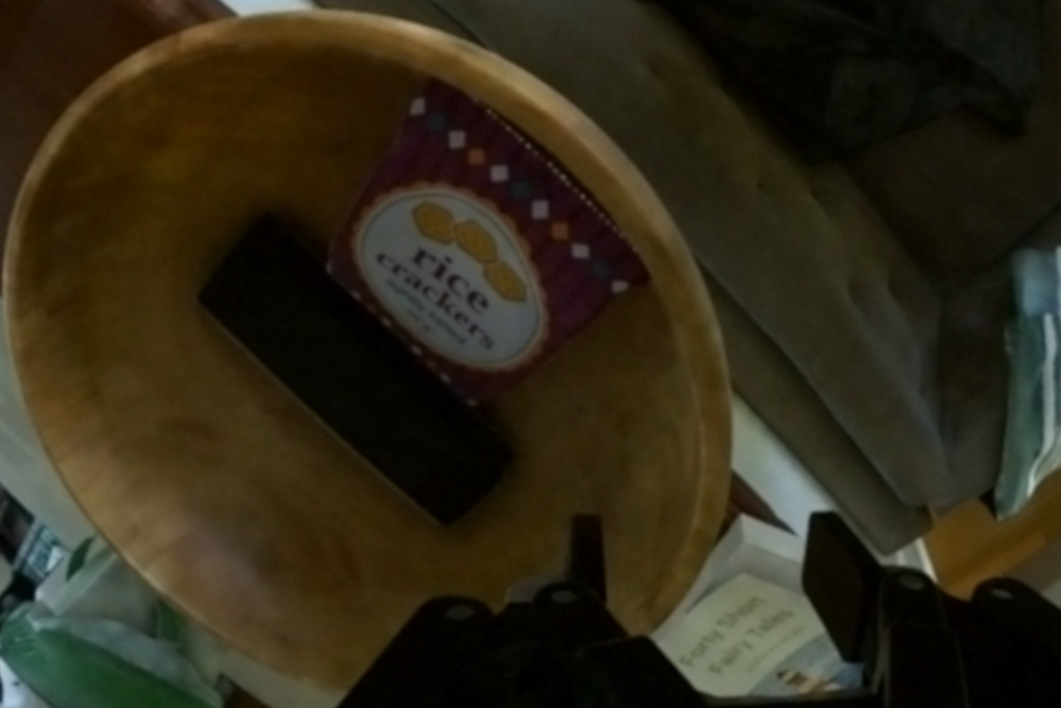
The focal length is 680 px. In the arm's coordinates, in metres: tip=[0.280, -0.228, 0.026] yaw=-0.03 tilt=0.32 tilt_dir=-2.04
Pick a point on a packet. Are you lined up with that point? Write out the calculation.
Packet: pixel (449, 226)
Where the gripper would land: (701, 434)
Gap right in the image ≈ -0.081 m
Gap up in the image ≈ 0.059 m
Image right, in the arm's axes = (cos(yaw), sin(yaw)) = (cos(-0.03), sin(-0.03)) = (1.000, -0.030)
Image up, in the arm's axes = (-sin(yaw), cos(yaw)) = (0.030, 1.000)
Move = gap right × image right + gap up × image up = -0.081 × (1.000, -0.030) + 0.059 × (0.030, 1.000) = (-0.079, 0.061) m
Target = tip + move = (0.280, -0.228) + (-0.079, 0.061) = (0.201, -0.167) m
Length of the move = √((-0.079)² + 0.061²) = 0.100 m
Lined up (within 0.02 m)? 0.100 ≥ 0.02, so no
